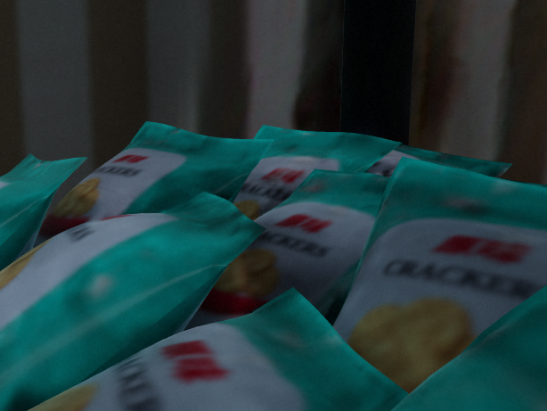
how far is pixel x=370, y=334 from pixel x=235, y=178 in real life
10.7 cm
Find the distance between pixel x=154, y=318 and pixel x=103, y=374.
2.9 cm
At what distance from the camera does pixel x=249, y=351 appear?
13.8 cm
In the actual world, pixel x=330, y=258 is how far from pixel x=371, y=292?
5.3 cm
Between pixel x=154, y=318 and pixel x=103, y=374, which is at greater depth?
pixel x=154, y=318
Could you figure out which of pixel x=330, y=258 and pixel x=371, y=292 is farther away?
pixel x=330, y=258
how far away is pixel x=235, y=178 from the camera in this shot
25.5 cm
